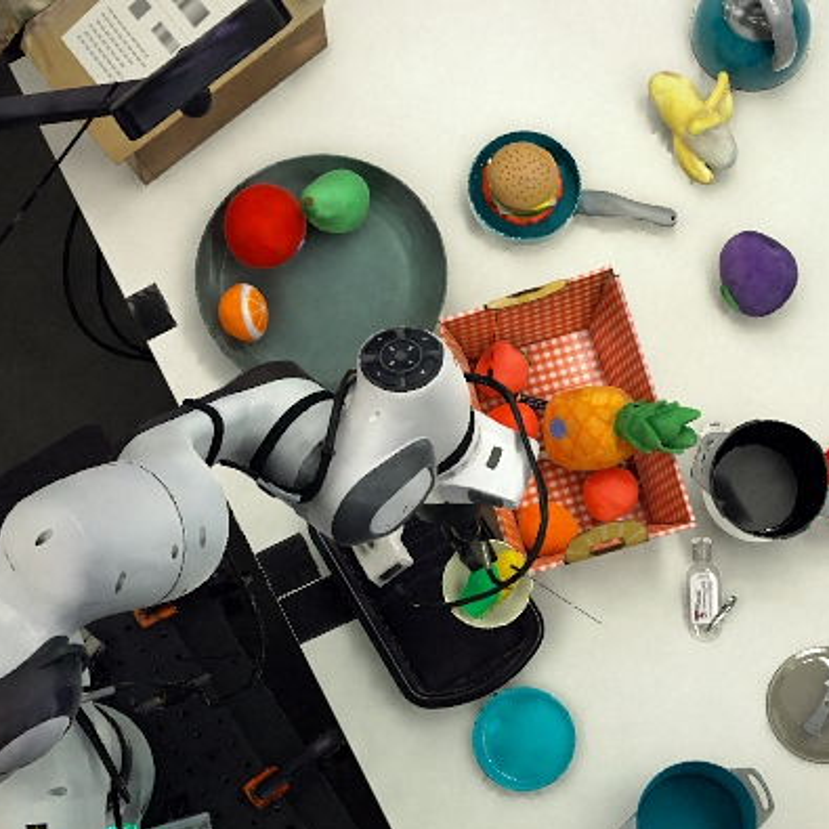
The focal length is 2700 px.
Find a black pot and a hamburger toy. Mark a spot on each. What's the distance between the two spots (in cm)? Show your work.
Black pot: pixel (741, 473), depth: about 264.6 cm
Hamburger toy: pixel (527, 175), depth: about 264.2 cm
Difference in the image plane: about 35.9 cm
Depth difference = 264.6 - 264.2 = 0.4 cm
Total distance = sqrt(difference in the image plane^2 + depth difference^2) = sqrt(35.9^2 + 0.4^2) = 35.9 cm
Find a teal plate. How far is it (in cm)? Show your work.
Pixel: (506, 729)
Opposite edges: (523, 686), (523, 791)
Size in the image = 791 - 686 = 105 px
Real size: about 10.0 cm
Depth = focal length * real size / size in the image = 2700 * 10.0 / 105 = 257.1 cm
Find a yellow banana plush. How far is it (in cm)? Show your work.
Pixel: (678, 105)
Opposite edges: (688, 79), (700, 184)
Size in the image = sqrt((700 - 688)^2 + (184 - 79)^2) = 106 px
Real size: about 10.4 cm
Depth = focal length * real size / size in the image = 2700 * 10.4 / 106 = 264.9 cm
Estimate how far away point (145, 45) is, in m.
2.62
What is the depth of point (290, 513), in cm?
264.2
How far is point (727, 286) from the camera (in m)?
2.66
